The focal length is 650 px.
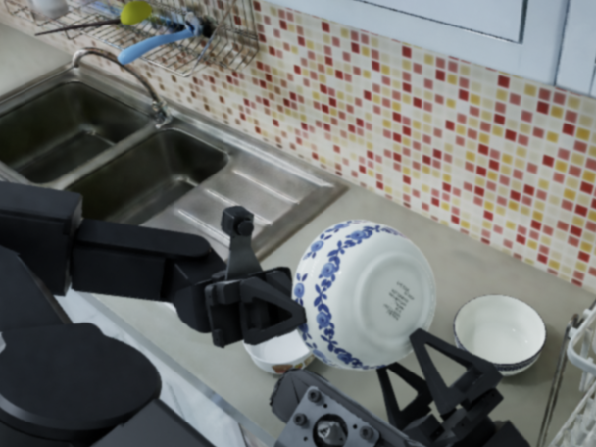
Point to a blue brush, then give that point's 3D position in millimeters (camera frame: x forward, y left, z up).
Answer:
(140, 48), at (1459, 343, 382)

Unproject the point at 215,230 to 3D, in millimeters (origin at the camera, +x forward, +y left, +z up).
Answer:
(1487, 186, -17)

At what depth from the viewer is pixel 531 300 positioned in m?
1.22

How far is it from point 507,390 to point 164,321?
2.157ft

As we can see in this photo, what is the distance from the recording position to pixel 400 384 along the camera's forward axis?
1.12m

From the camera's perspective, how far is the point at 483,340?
1158 mm

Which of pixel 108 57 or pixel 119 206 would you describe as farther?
pixel 119 206

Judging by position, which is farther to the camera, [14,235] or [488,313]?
[488,313]

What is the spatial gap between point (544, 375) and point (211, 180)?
90.8cm

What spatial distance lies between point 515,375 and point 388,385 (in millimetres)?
498

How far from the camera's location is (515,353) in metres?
1.13

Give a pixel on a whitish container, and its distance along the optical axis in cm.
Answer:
(53, 5), 176.7 cm

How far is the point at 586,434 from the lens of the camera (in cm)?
98.7

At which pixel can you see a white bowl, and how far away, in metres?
(370, 275), 0.598 metres

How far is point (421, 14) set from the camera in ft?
2.40

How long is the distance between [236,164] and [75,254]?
3.143ft

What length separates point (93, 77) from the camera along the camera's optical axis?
2116mm

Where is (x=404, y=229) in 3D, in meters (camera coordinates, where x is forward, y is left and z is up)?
(1.408, -0.230, -0.014)

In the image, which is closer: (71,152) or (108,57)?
(108,57)

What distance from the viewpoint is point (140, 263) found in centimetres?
75.2
